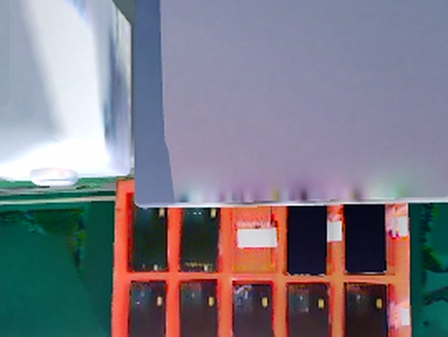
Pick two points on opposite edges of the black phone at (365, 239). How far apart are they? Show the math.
Actual size: about 7.5 cm
Opposite edges: (345, 239), (386, 239)
Apparent size = 386 - 345 = 41 px
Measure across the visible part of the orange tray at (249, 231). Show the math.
Actual size: about 56.9 cm
Opposite edges: (112, 275), (409, 288)
Apparent size = sqrt((409 - 112)^2 + (288 - 275)^2) = 297 px
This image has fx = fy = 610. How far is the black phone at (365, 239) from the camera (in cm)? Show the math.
Distance = focal length * actual size / apparent size = 610 * 7.5 / 41 = 111.6 cm
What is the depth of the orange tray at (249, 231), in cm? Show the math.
Distance = focal length * actual size / apparent size = 610 * 56.9 / 297 = 116.9 cm
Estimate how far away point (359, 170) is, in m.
0.665
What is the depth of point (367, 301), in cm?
113.0
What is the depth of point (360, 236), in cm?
114.7
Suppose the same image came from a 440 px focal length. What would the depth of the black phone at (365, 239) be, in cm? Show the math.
Distance = focal length * actual size / apparent size = 440 * 7.5 / 41 = 80.5 cm
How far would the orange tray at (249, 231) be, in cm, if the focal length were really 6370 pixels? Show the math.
Distance = focal length * actual size / apparent size = 6370 * 56.9 / 297 = 1220.4 cm
